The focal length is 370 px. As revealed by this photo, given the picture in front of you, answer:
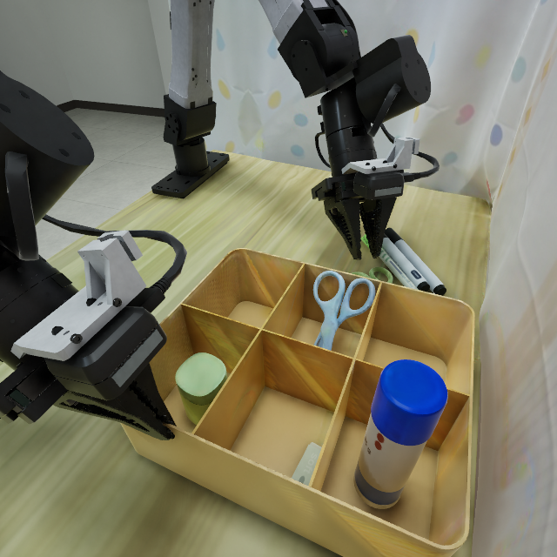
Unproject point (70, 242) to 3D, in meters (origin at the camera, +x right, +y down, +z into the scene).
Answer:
(-1.093, -0.189, 1.920)

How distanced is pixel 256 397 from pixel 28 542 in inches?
7.76

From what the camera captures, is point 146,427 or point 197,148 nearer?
point 146,427

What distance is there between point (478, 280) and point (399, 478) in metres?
0.33

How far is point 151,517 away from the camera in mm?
279

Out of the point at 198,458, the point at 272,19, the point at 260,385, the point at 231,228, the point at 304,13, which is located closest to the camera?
the point at 198,458

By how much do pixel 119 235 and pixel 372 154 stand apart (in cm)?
35.1

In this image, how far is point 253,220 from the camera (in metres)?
0.62

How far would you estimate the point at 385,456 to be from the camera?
0.23 metres

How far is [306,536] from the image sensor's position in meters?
0.26

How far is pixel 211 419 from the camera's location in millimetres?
261

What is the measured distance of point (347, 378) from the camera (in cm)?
27.4

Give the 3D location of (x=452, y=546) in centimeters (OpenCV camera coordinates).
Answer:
(9.1, 13.9, 19.1)

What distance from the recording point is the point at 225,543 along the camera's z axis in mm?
265

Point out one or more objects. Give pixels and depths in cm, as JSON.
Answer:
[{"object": "black white marker", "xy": [433, 285], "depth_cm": 46.0}, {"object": "blue scissors", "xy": [332, 320], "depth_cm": 36.0}, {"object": "glue bottle", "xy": [379, 459], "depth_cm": 23.6}]

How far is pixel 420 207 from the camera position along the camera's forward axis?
2.108 feet

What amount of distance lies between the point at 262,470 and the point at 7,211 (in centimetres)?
20.1

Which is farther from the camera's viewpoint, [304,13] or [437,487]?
[304,13]
